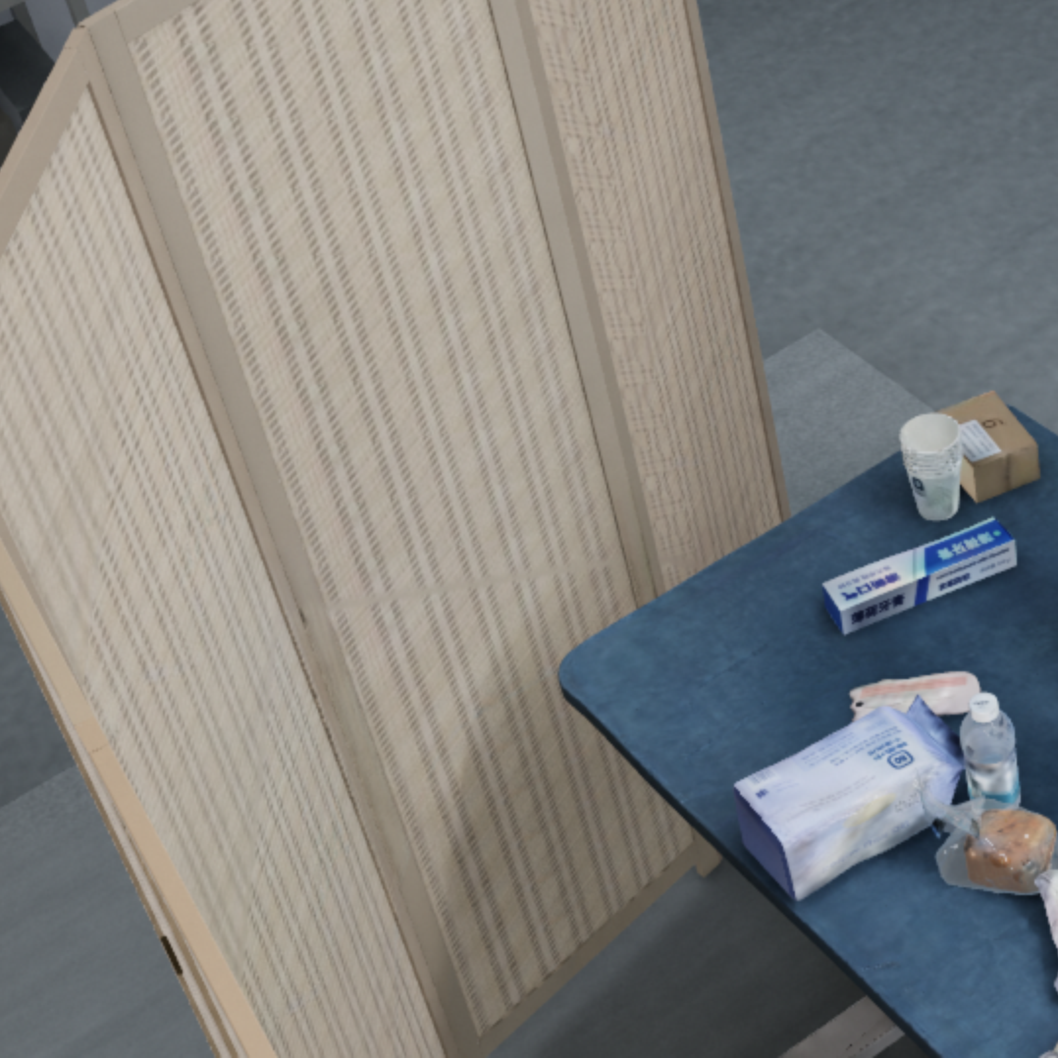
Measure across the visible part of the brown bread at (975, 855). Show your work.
Real size ≈ 9.6 cm
Edges: (964, 886), (996, 801)
Size in pixels = √((996 − 964)² + (886 − 801)²) = 91 px
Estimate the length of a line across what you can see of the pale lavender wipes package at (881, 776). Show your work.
Real size ≈ 25.7 cm
Edges: (749, 851), (955, 734)
Size in pixels = √((955 − 749)² + (851 − 734)²) = 237 px
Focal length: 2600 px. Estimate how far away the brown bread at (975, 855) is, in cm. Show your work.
Distance from the camera = focal length × real size / size in pixels = 2600 × 9.6 / 91 = 274.3 cm
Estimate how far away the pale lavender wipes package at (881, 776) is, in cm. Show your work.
Distance from the camera = focal length × real size / size in pixels = 2600 × 25.7 / 237 = 281.9 cm
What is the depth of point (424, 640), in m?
3.17
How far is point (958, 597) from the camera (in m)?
3.08
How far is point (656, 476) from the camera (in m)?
3.44
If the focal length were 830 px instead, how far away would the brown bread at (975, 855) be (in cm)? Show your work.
Distance from the camera = focal length × real size / size in pixels = 830 × 9.6 / 91 = 87.6 cm
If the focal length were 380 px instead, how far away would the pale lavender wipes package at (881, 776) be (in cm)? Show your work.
Distance from the camera = focal length × real size / size in pixels = 380 × 25.7 / 237 = 41.2 cm
